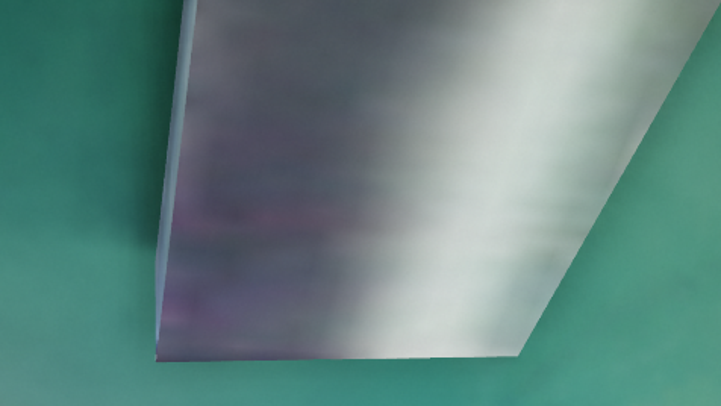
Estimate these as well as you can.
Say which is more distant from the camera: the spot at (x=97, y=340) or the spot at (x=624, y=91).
Probably the spot at (x=97, y=340).
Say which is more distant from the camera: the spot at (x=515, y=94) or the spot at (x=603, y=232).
Probably the spot at (x=603, y=232).
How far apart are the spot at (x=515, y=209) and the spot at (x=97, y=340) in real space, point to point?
I'd say 4.1 cm.
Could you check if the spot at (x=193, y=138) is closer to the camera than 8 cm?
no
